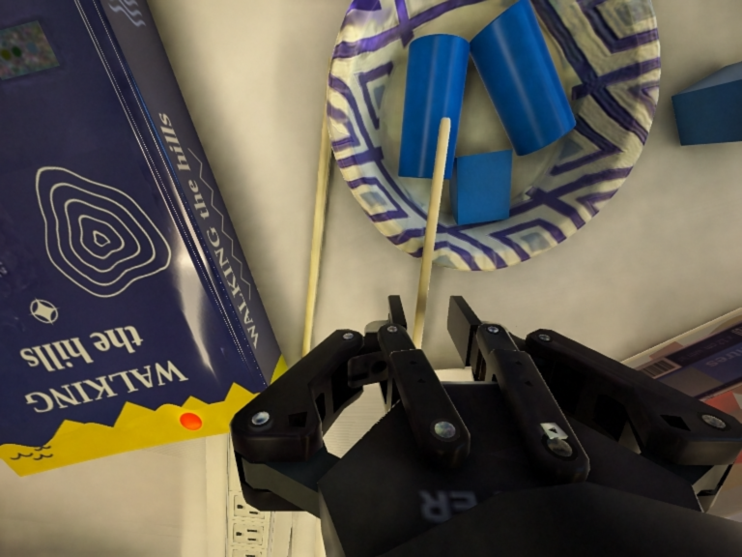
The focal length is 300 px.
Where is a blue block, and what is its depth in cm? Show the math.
Position in the image: (482, 179)
Endpoints: (478, 153), (487, 221)
Apparent span = √((487 − 478)² + (221 − 153)²) = 69 px
Physical span ≈ 3.7 cm
Depth = focal length × physical span ÷ apparent span = 300 × 3.7 ÷ 69 = 16.1 cm
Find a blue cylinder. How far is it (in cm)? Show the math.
Position in the image: (500, 48)
Endpoints: (496, 17), (545, 146)
Apparent span = √((545 − 496)² + (146 − 17)²) = 138 px
Physical span ≈ 6.1 cm
Depth = focal length × physical span ÷ apparent span = 300 × 6.1 ÷ 138 = 13.3 cm
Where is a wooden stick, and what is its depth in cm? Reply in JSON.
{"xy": [438, 181], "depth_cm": 13.3}
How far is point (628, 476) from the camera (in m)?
0.067
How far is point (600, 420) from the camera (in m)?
0.104
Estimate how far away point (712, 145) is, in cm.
17.7
